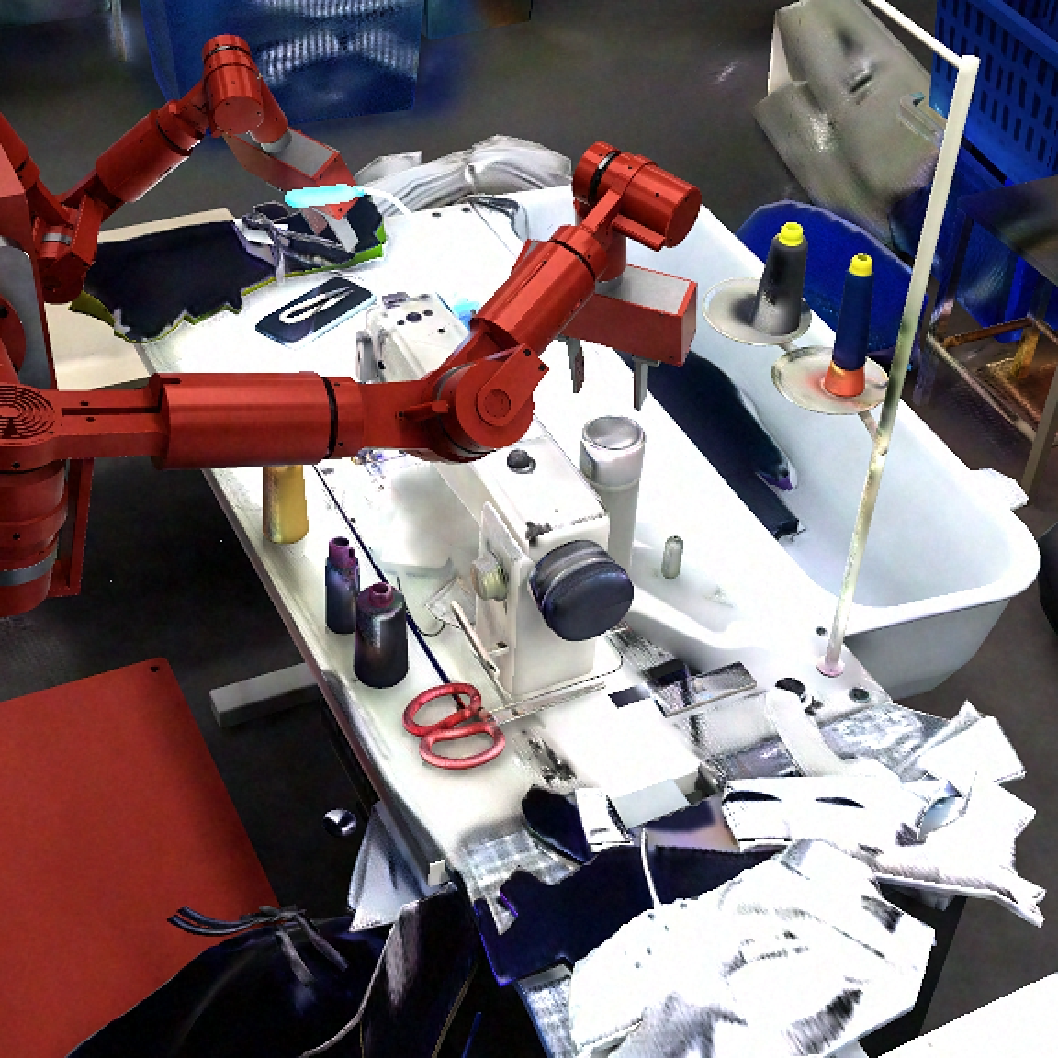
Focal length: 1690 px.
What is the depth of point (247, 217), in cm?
209.1
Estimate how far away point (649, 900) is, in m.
1.442
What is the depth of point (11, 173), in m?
1.277
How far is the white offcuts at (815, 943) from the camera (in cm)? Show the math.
Real span ≈ 27.9 cm
Opposite edges: (602, 943), (934, 943)
Apparent span = 934 - 602 = 332 px
Depth = focal length · real span / apparent span = 1690 · 27.9 / 332 = 142.0 cm
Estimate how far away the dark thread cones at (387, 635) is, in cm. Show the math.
Real span ≈ 5.0 cm
Opposite edges: (354, 635), (407, 635)
Apparent span = 407 - 354 = 53 px
Depth = focal length · real span / apparent span = 1690 · 5.0 / 53 = 159.4 cm
